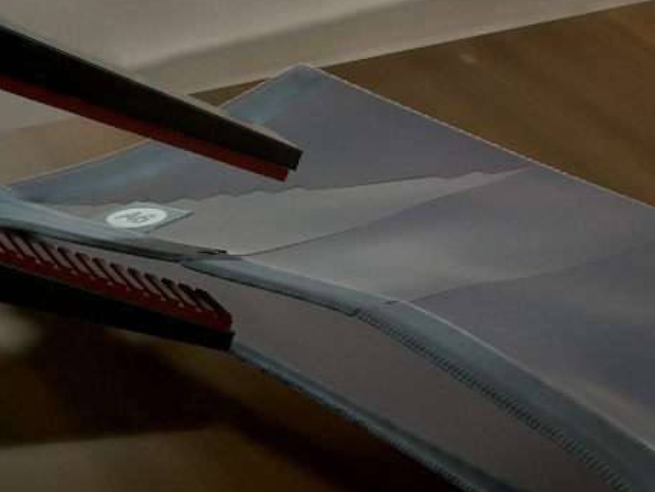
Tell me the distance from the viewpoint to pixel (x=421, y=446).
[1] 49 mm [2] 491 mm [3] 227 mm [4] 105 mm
2
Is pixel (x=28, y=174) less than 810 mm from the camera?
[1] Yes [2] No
1
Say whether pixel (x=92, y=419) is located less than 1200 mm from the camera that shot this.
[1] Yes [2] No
1
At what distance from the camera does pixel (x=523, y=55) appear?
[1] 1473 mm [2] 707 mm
2
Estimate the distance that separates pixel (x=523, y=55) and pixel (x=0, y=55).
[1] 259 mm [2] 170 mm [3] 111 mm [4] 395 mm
1
